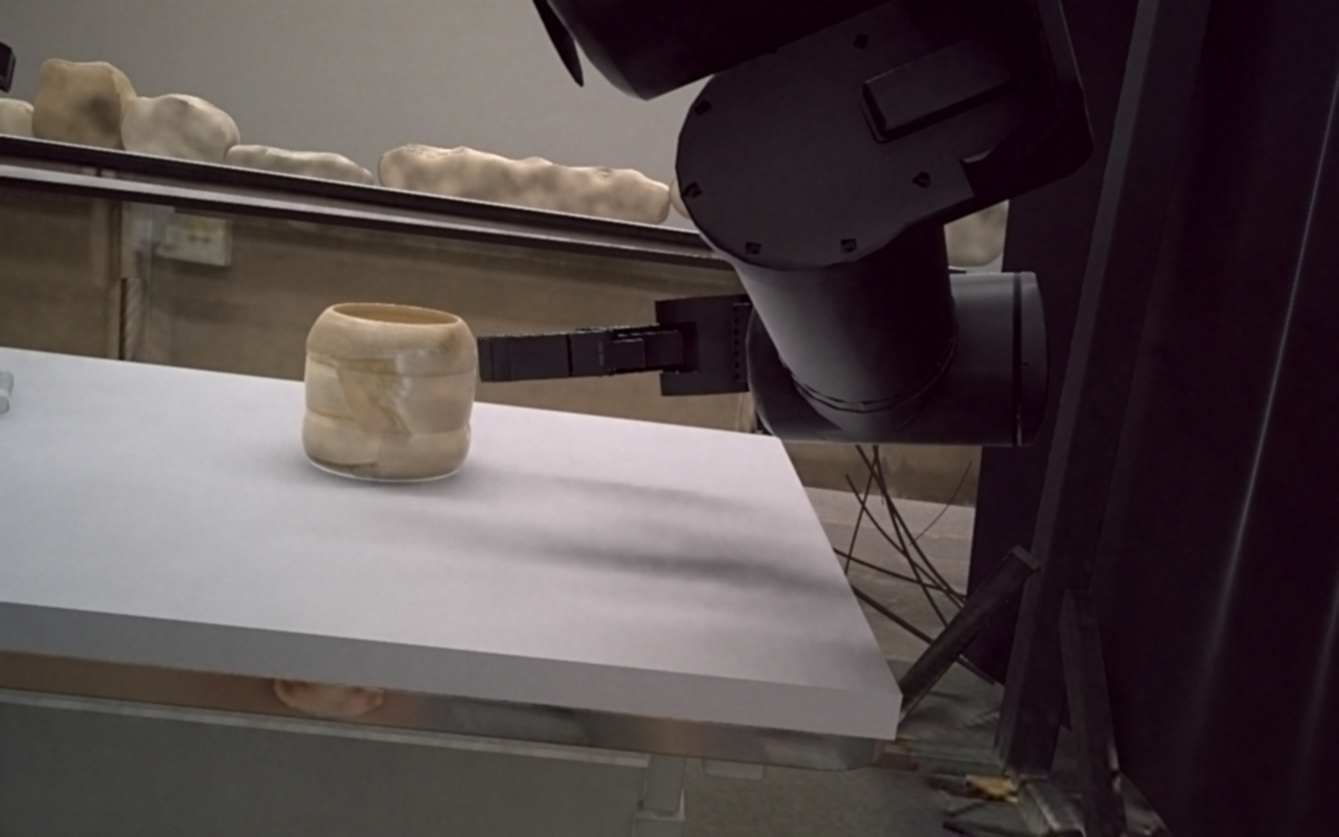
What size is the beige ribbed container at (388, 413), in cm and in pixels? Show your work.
True size ~ 10.4 cm
Edges: (304, 387), (473, 399)
Size in pixels = sqrt((473 - 304)**2 + (399 - 387)**2) = 169 px
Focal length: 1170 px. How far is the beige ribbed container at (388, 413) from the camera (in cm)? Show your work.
Distance = focal length * true size / size in pixels = 1170 * 10.4 / 169 = 72.0 cm
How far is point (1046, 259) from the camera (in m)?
1.844
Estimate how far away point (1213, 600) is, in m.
1.624
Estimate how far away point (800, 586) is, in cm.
62.5
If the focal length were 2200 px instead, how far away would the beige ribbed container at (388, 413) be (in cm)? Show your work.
Distance = focal length * true size / size in pixels = 2200 * 10.4 / 169 = 135.4 cm
